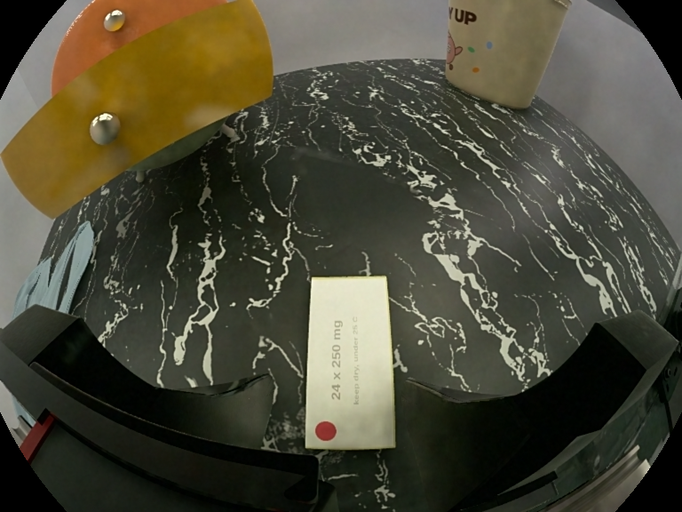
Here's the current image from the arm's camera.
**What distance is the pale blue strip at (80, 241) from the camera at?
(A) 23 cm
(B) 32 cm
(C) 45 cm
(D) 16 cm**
(A)

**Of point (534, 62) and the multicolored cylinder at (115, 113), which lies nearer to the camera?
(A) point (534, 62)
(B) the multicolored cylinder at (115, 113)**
(B)

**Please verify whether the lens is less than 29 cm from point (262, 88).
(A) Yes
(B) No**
(A)

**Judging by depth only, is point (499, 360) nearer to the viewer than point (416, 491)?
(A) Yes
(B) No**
(B)

